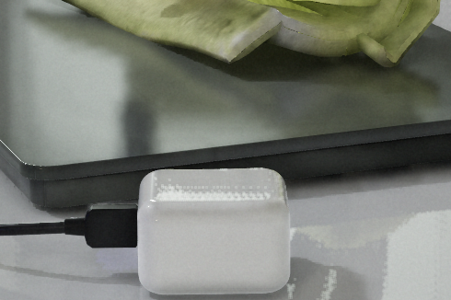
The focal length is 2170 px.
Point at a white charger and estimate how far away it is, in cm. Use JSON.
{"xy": [179, 248], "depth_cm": 63.7}
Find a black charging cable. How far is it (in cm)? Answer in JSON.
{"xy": [40, 226], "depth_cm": 66.6}
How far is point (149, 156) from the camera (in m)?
0.735
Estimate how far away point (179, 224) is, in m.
0.635
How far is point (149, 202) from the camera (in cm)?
63.9
